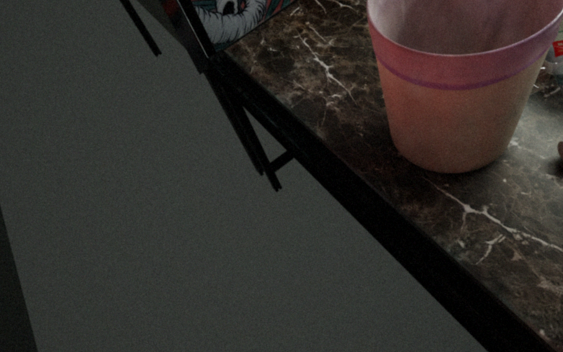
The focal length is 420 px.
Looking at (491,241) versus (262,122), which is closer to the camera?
(491,241)

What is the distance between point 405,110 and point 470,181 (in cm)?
19.6

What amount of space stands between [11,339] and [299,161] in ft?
4.403

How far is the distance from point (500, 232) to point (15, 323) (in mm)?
1747

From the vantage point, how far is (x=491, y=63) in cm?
53.1

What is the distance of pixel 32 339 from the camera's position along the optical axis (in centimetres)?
167.3

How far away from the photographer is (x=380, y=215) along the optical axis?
795mm

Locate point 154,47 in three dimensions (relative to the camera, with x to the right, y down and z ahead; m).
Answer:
(-0.749, -0.760, 2.497)

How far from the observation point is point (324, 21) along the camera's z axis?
3.619ft

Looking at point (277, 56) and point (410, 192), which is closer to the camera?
point (410, 192)

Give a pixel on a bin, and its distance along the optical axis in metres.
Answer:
(418, 121), 0.675 metres

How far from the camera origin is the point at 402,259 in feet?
2.635

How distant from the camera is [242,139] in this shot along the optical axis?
5.366 ft

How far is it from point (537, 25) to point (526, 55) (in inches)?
5.56

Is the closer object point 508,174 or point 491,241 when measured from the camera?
point 491,241

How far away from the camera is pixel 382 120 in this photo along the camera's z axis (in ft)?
2.884

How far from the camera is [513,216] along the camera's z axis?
703 millimetres

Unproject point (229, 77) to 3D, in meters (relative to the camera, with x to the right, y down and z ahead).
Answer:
(-0.135, -0.259, 1.111)
